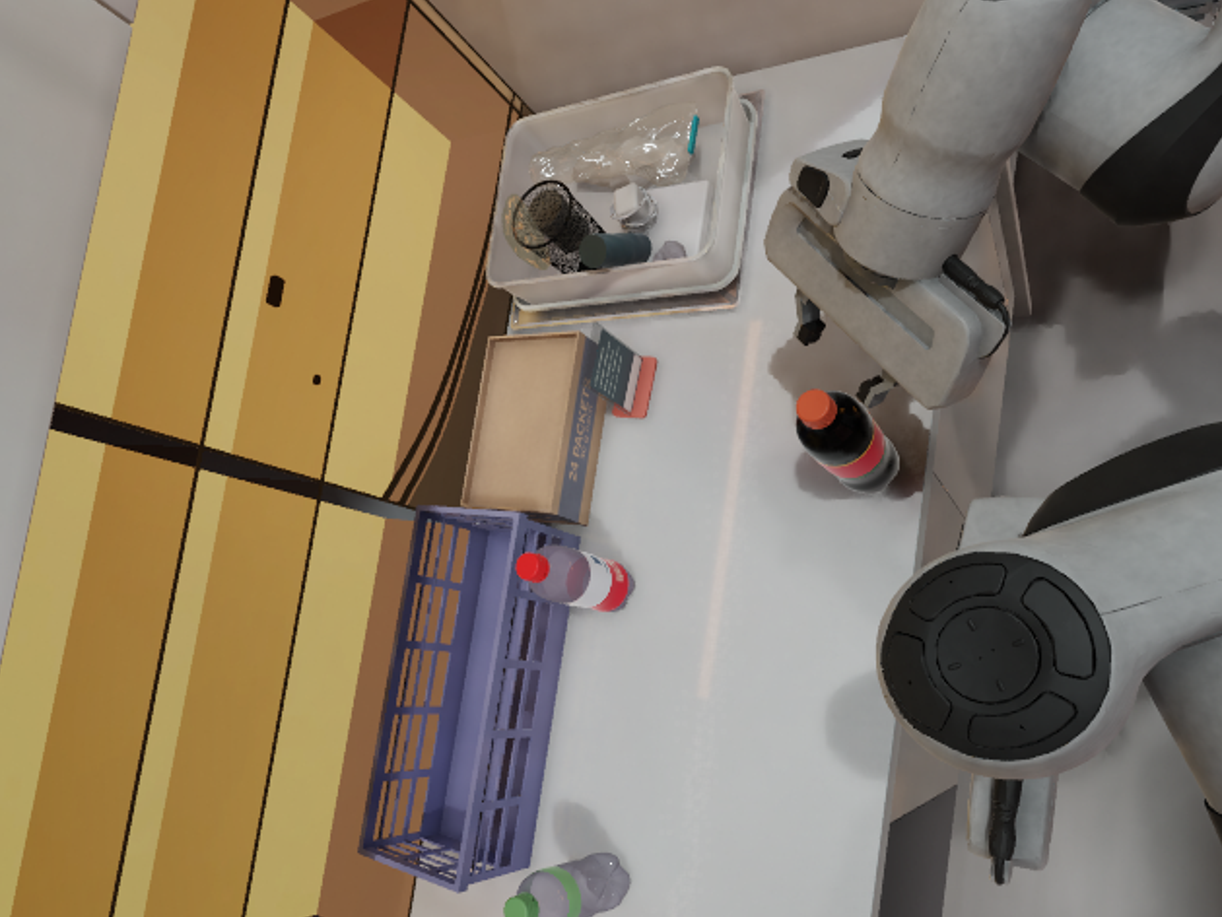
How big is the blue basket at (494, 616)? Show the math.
True span ≈ 44.1 cm
Edge pixels: (439, 885), (501, 511)
Span in pixels = √((501 − 439)² + (885 − 511)²) = 379 px
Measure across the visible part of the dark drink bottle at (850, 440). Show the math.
True span ≈ 6.1 cm
Edge pixels: (824, 468), (872, 419)
Span in pixels = √((872 − 824)² + (468 − 419)²) = 69 px
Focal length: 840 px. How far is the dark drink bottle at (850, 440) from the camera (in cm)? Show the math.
Depth = focal length × true span / span in pixels = 840 × 6.1 / 69 = 74.3 cm
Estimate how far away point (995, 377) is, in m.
1.425
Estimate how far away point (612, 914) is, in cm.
98.9
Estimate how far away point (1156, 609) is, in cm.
26.3
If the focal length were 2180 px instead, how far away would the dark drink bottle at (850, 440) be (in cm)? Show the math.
Depth = focal length × true span / span in pixels = 2180 × 6.1 / 69 = 192.7 cm
